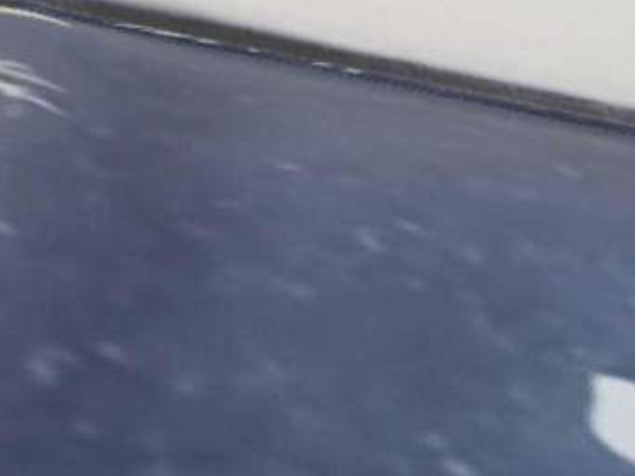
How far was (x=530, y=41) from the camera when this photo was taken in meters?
0.43

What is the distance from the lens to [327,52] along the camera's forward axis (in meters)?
0.47

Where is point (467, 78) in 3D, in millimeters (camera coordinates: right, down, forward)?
(41, -44, 447)

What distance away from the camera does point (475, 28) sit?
1.443ft

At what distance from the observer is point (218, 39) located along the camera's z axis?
48.6cm

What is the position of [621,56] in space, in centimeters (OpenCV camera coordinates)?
(7.8, -4.7, 42.1)

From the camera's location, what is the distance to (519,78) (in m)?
0.44

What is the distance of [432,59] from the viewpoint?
450 millimetres

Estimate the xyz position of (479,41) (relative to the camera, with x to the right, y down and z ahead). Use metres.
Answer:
(0.044, -0.053, 0.441)

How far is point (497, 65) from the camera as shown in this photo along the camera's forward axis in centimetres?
44.1

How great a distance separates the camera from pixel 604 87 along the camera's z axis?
427 mm

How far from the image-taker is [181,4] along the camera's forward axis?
0.49 m
